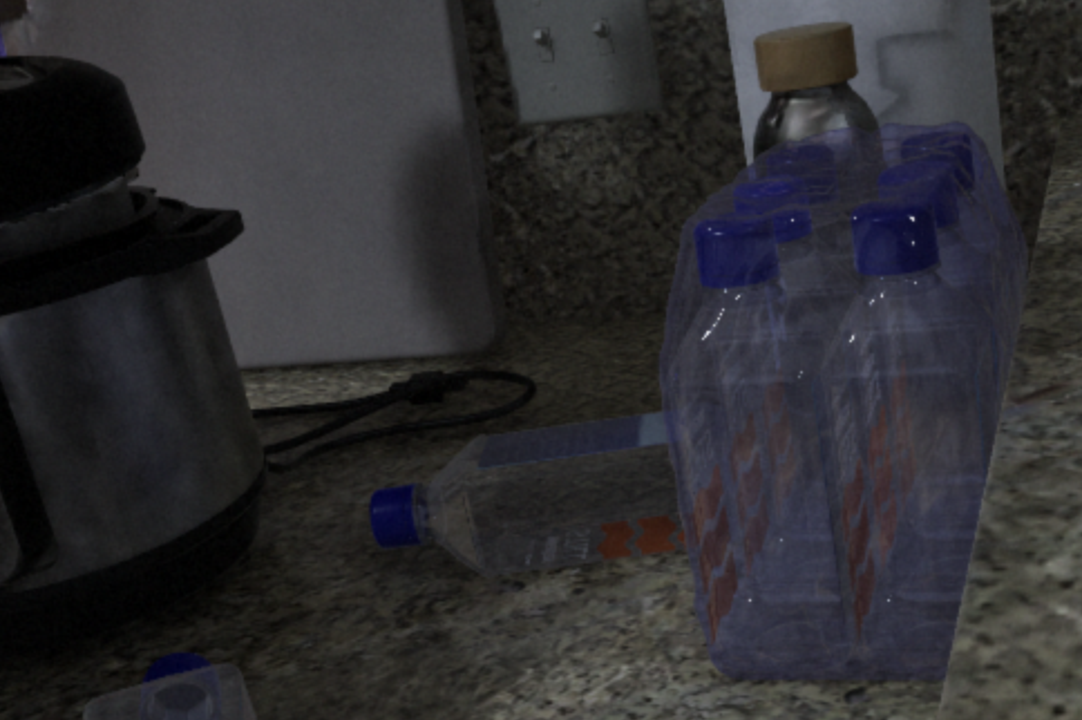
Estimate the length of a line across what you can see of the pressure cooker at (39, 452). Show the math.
Real size ≈ 18.9 cm
Edges: (19, 255), (59, 646)
Apparent size = √((59 − 19)² + (646 − 255)²) = 393 px
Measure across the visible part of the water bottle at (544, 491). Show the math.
Real size ≈ 7.3 cm
Edges: (535, 429), (555, 567)
Apparent size = √((555 − 535)² + (567 − 429)²) = 139 px
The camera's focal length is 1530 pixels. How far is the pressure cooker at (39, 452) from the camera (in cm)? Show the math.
Depth = focal length × real size ÷ apparent size = 1530 × 18.9 ÷ 393 = 73.6 cm
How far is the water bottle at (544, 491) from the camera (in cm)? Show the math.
Depth = focal length × real size ÷ apparent size = 1530 × 7.3 ÷ 139 = 80.4 cm
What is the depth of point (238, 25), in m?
1.119
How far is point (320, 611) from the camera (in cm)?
76.0
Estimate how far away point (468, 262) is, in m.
1.110
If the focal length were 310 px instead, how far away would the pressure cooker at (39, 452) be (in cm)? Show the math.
Depth = focal length × real size ÷ apparent size = 310 × 18.9 ÷ 393 = 14.9 cm
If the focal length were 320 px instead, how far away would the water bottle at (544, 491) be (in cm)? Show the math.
Depth = focal length × real size ÷ apparent size = 320 × 7.3 ÷ 139 = 16.8 cm
